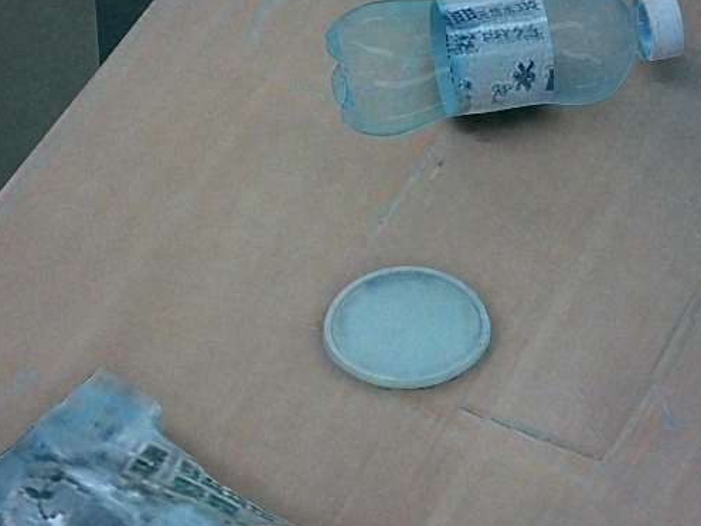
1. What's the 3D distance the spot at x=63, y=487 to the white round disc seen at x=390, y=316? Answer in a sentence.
The estimated distance from the white round disc seen at x=390, y=316 to the spot at x=63, y=487 is 7.0in.
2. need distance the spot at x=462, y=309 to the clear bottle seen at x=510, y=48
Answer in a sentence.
From the spot at x=462, y=309 to the clear bottle seen at x=510, y=48 it is 5.1in.
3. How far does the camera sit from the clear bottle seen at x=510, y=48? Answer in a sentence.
The camera sees the clear bottle seen at x=510, y=48 at a depth of 48.2in.
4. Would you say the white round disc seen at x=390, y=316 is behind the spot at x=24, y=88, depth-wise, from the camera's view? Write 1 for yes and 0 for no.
0
